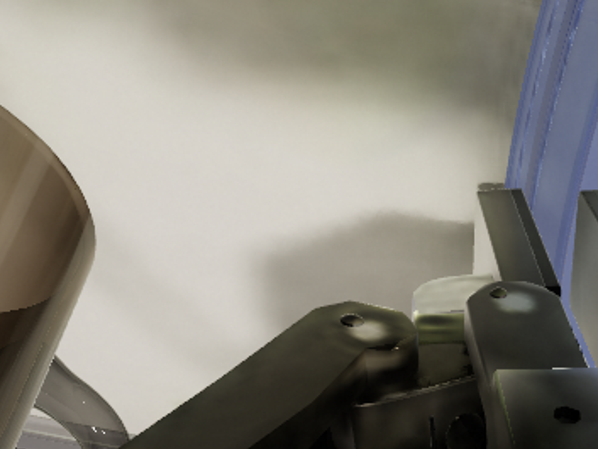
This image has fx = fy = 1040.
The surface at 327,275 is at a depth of 0.19 meters.
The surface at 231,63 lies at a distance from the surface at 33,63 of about 0.03 meters.
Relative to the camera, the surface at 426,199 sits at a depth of 0.17 meters.
